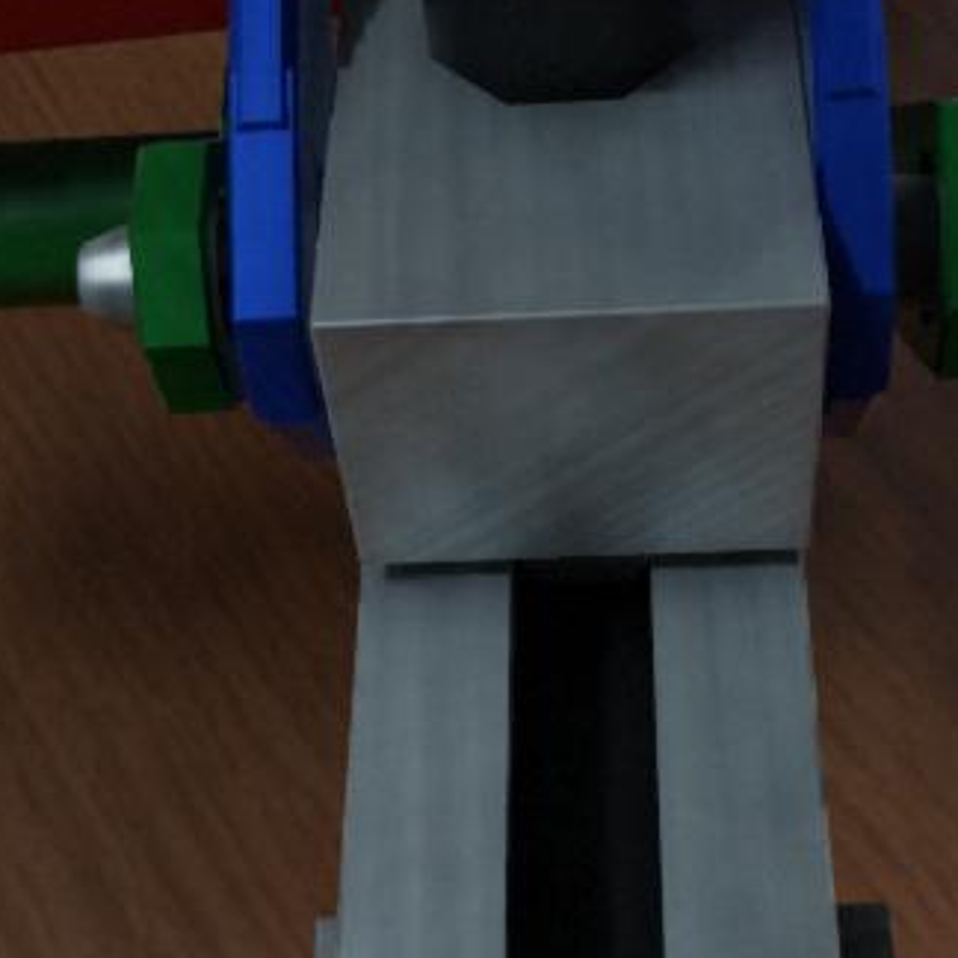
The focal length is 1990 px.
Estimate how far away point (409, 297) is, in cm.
9.2
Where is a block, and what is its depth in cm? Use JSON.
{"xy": [586, 39], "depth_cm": 9.7}
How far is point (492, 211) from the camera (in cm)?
9.5
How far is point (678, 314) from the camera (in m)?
0.091
